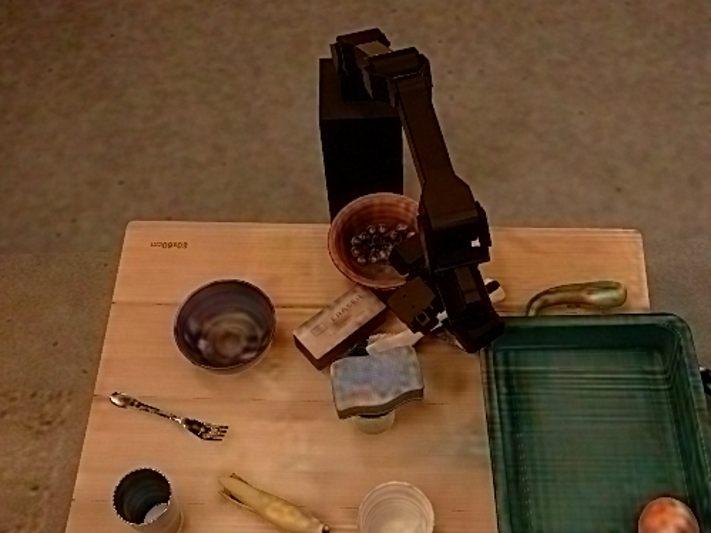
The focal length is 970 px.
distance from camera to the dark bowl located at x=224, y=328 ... 1.41 m
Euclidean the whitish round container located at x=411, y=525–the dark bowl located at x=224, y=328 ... 0.39 m
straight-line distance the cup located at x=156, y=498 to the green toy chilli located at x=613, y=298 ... 0.69 m
